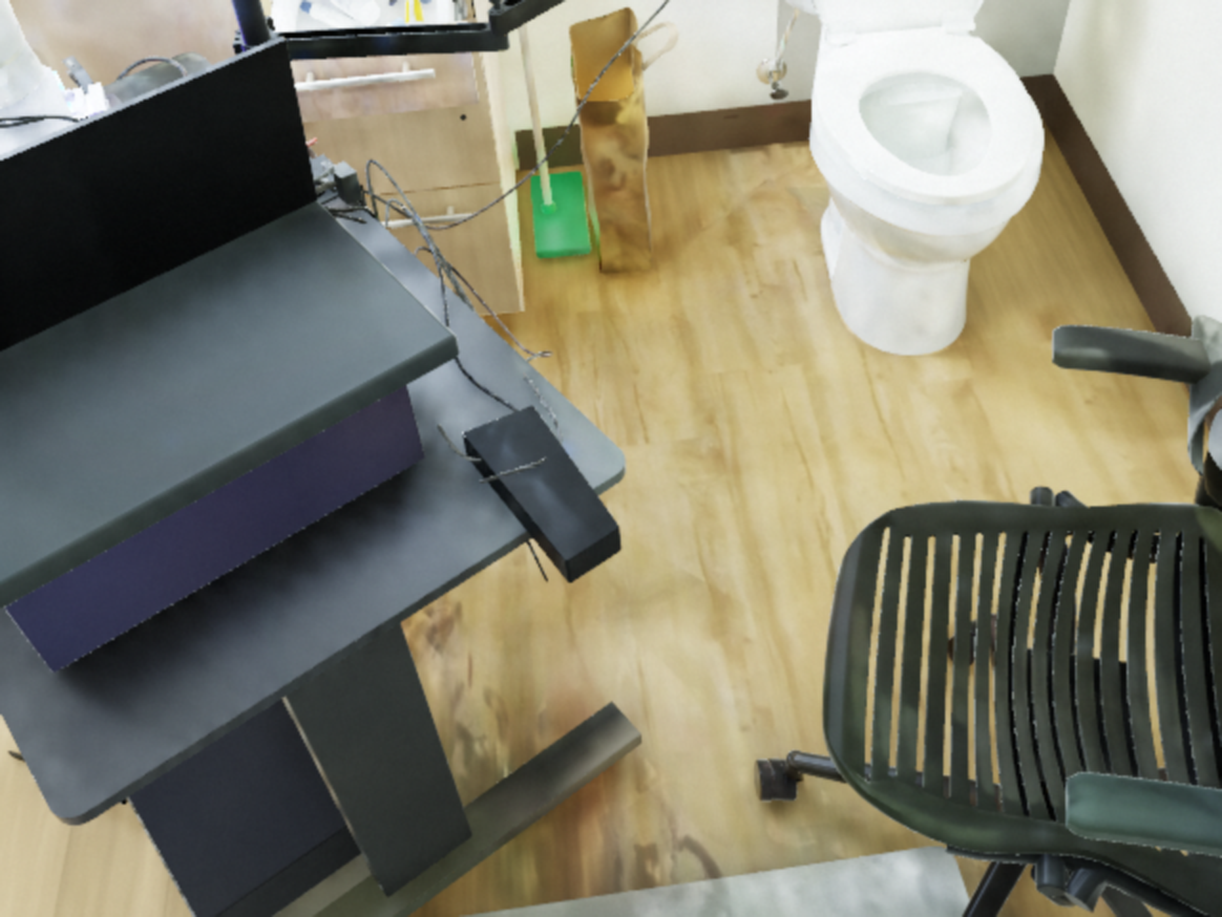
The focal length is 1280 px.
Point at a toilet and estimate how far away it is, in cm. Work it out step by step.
Location: (850, 75)
Endpoints: (823, 127), (1031, 108)
Apparent size = sqrt((1031 - 823)^2 + (127 - 108)^2) = 209 px
Physical size ≈ 33.9 cm
Distance from the camera = focal length * physical size / apparent size = 1280 * 33.9 / 209 = 207.6 cm
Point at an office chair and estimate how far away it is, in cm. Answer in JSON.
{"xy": [1053, 742], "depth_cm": 132.8}
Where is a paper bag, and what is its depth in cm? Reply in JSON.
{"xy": [611, 151], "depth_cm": 228.6}
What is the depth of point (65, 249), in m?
1.167
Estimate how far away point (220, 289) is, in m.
1.243
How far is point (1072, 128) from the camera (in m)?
2.611
